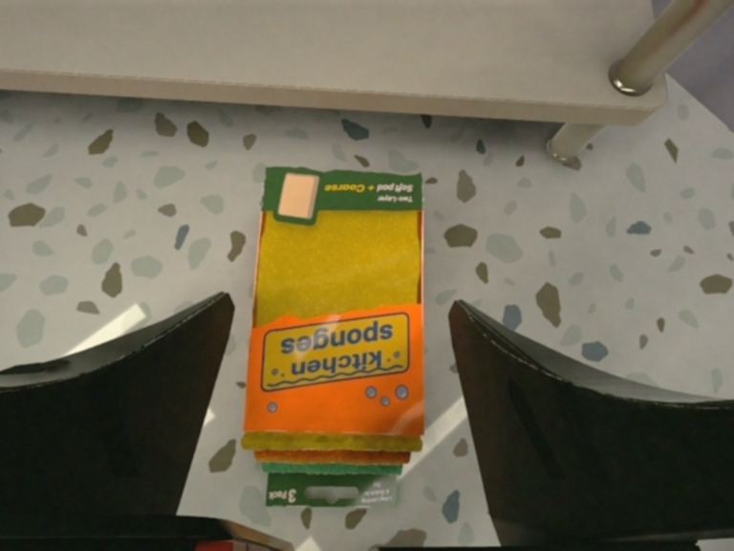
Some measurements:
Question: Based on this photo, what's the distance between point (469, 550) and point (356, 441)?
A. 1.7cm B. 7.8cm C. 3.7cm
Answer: B. 7.8cm

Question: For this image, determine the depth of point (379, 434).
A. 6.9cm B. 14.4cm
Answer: B. 14.4cm

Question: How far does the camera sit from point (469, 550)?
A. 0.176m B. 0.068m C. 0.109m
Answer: B. 0.068m

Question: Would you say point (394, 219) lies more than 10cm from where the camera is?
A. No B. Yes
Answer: B. Yes

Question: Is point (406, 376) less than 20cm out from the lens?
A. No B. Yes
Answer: B. Yes

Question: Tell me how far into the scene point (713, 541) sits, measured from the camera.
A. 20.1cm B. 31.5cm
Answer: A. 20.1cm

